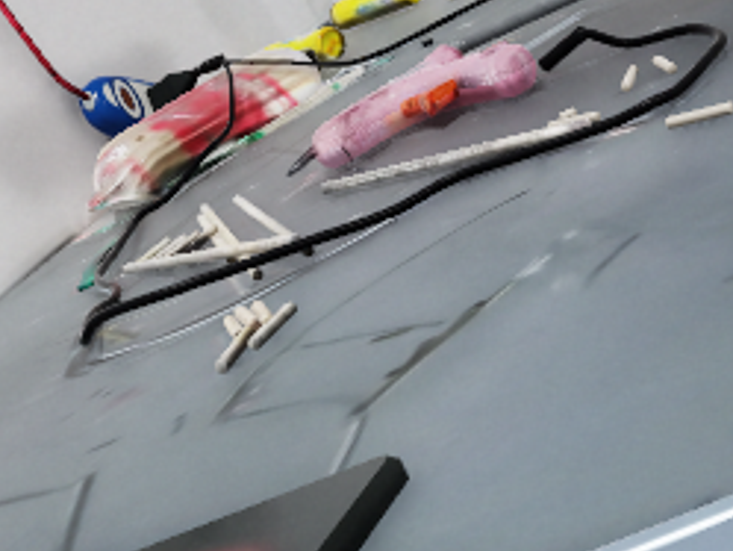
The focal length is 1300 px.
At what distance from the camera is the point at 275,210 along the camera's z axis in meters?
0.706

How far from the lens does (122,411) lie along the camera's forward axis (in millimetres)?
502

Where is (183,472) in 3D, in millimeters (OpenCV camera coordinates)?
(-57, 62, 411)

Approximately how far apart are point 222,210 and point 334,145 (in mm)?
93

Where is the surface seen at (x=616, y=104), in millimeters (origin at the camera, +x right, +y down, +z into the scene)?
(111, -76, 578)

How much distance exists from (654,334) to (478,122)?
0.345 m

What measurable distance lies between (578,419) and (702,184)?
14.5 cm

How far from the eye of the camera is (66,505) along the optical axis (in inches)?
17.12

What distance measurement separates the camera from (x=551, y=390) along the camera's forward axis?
0.340 metres

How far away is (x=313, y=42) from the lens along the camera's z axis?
3.761ft

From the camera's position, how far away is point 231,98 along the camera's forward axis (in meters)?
0.952

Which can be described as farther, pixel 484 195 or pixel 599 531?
pixel 484 195

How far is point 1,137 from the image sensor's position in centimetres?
90.4

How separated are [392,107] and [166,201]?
0.222m

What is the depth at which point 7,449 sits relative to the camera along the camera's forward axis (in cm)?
52.7
